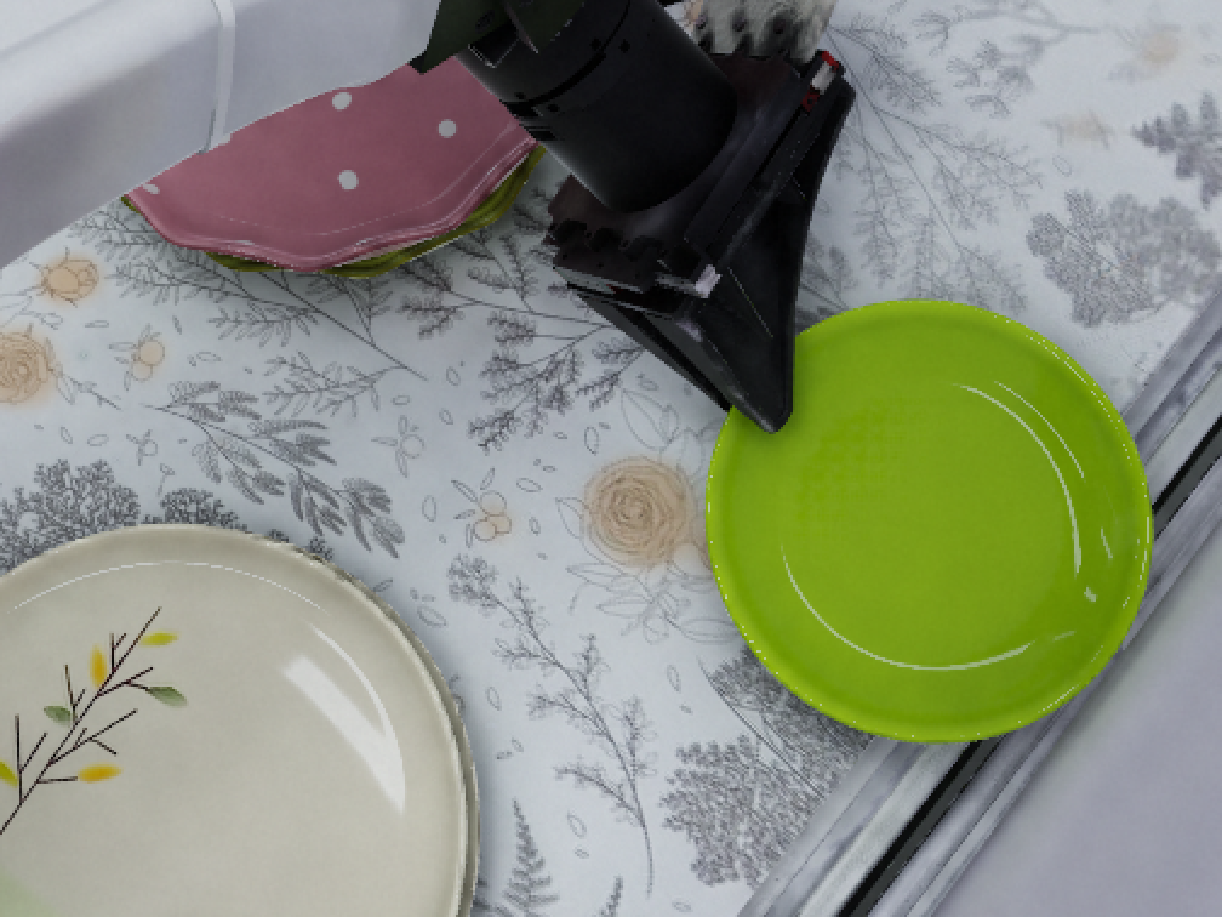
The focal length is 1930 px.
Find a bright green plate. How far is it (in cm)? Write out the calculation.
Pixel: (983, 510)
Endpoints: (784, 686), (1076, 361)
Span in the image = sqrt((1076 - 784)^2 + (686 - 361)^2) = 437 px
Real span ≈ 15.2 cm
Depth = focal length * real span / span in the image = 1930 * 15.2 / 437 = 67.1 cm
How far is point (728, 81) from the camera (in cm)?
61.6
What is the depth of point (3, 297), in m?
0.73
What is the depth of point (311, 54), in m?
0.46
